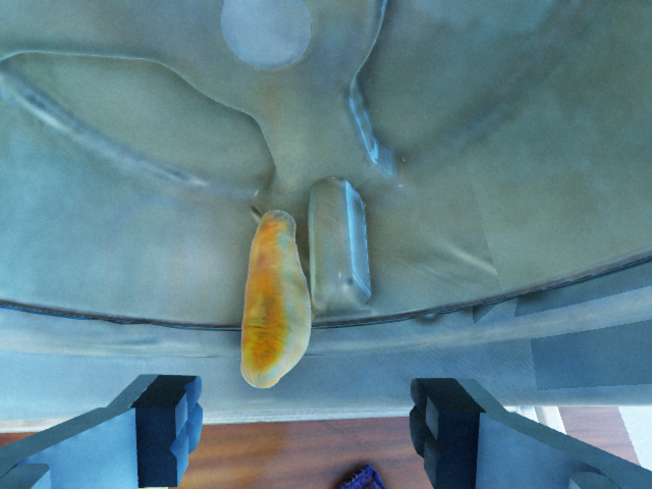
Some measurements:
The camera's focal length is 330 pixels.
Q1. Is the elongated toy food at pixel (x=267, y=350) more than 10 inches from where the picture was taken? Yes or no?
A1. no

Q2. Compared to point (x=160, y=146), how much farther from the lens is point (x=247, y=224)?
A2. 1.2 inches

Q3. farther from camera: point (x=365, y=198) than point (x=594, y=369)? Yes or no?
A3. yes

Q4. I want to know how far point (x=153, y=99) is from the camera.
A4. 5.6 inches

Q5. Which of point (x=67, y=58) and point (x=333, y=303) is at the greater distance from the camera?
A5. point (x=333, y=303)

